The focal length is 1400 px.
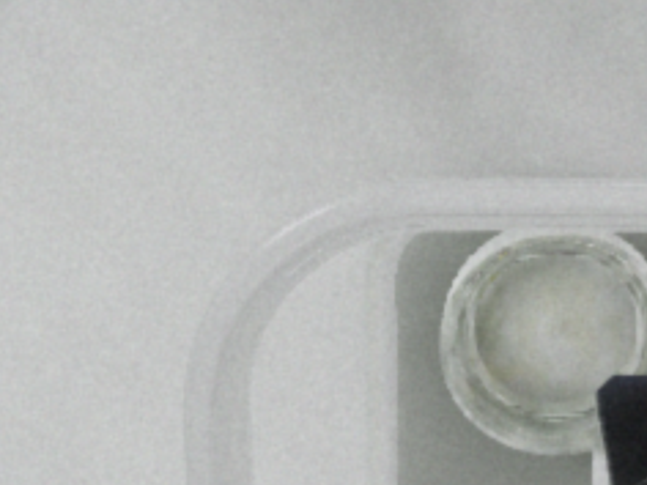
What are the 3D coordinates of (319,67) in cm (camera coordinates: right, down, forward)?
(0.0, -2.4, 18.9)

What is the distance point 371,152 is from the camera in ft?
0.628

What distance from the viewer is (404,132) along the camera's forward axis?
19.0cm

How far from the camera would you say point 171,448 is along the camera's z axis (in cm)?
20.8

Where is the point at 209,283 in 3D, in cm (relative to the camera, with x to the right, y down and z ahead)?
(-1.6, 0.6, 20.0)

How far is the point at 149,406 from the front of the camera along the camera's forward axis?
207 mm

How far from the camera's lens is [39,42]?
19.2cm

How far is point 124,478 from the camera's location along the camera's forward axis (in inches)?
8.30

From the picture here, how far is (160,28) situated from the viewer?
7.46 inches

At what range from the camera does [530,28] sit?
0.184m

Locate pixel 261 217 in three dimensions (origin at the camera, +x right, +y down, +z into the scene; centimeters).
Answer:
(-0.8, -0.3, 19.6)

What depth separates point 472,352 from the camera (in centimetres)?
19.2
